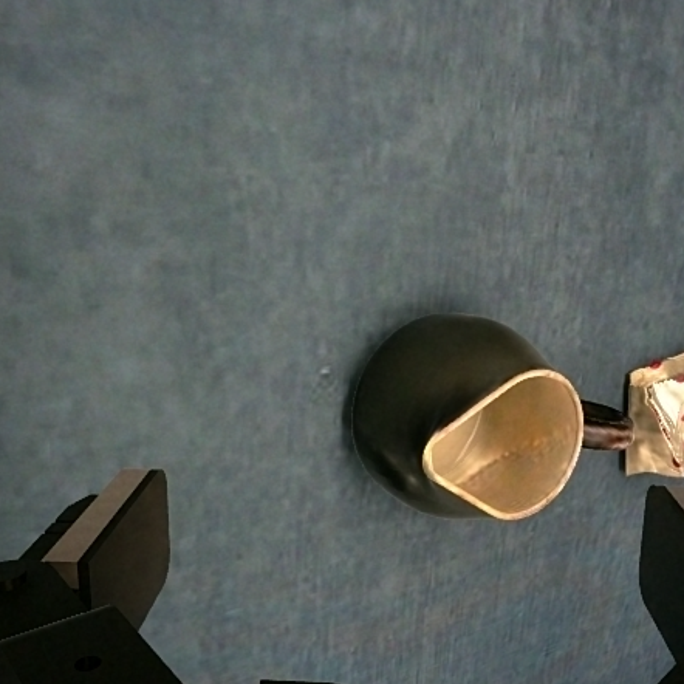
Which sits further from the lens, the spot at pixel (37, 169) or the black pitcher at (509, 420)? The black pitcher at (509, 420)
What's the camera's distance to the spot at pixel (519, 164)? 37.8cm
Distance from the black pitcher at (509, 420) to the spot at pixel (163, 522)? 26.2cm
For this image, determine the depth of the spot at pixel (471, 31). 34.9cm
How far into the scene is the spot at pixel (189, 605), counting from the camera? 33.4cm
